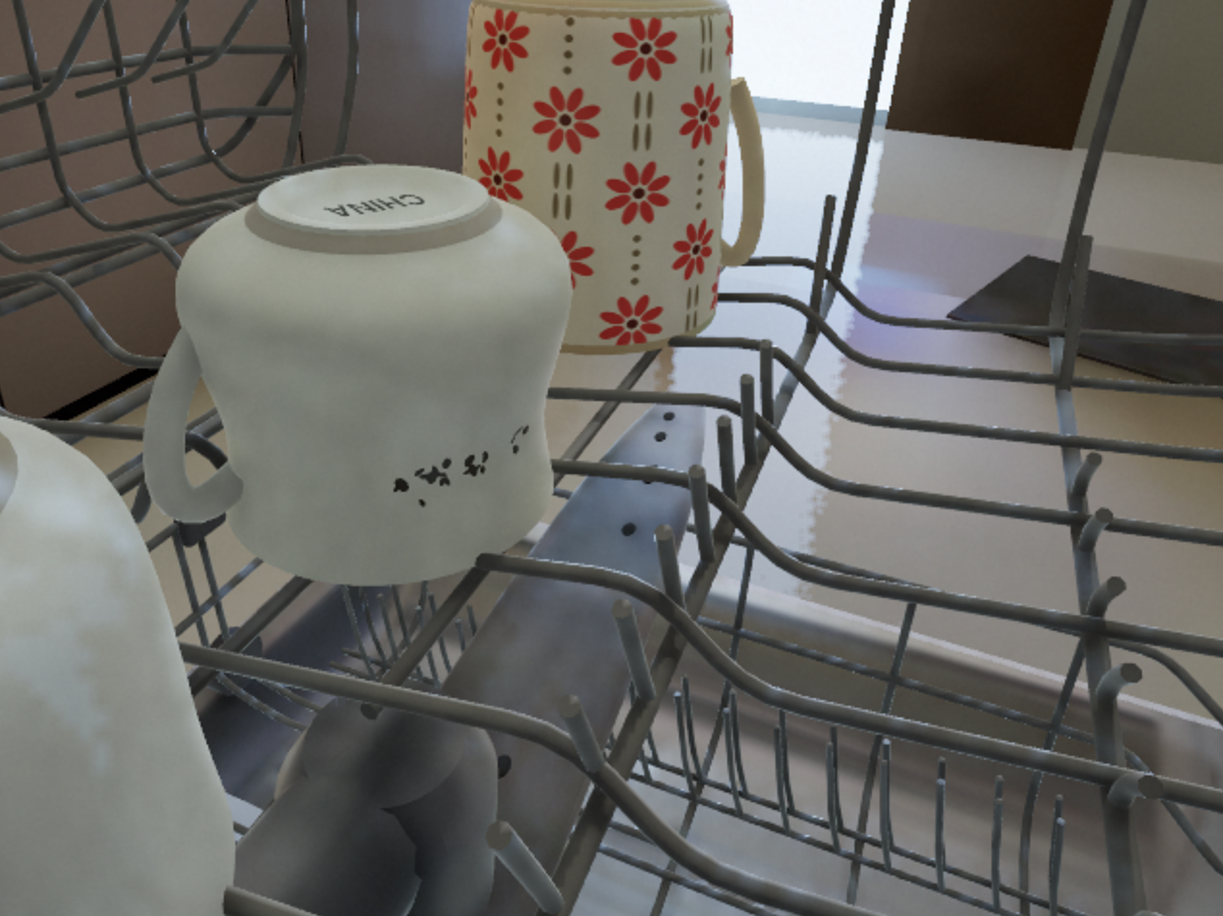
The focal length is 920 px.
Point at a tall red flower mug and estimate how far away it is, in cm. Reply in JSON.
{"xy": [585, 134], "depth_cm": 23.3}
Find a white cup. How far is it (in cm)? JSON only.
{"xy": [415, 396], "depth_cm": 15.2}
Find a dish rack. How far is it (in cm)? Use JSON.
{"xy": [1056, 835], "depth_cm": 37.6}
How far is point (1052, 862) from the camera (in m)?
0.396
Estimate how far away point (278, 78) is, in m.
0.405
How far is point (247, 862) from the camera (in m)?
0.148
